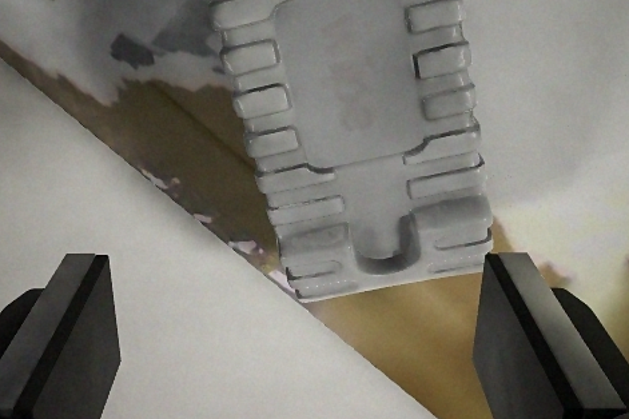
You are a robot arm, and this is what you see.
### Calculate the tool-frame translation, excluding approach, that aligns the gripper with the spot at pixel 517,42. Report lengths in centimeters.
right by 6.6 centimeters, up by 2.8 centimeters

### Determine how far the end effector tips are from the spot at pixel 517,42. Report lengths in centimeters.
~11.9 centimeters

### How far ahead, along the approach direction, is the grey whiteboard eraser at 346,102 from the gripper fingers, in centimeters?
~4.2 centimeters

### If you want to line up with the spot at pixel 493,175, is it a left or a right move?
right

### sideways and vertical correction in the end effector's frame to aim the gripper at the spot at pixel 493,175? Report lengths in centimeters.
right by 6.4 centimeters, down by 1.5 centimeters

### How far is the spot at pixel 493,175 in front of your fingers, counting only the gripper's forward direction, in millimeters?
~96 millimeters

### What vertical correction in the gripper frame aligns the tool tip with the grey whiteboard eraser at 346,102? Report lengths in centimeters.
up by 2.5 centimeters

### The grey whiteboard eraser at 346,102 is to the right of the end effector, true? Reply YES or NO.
YES

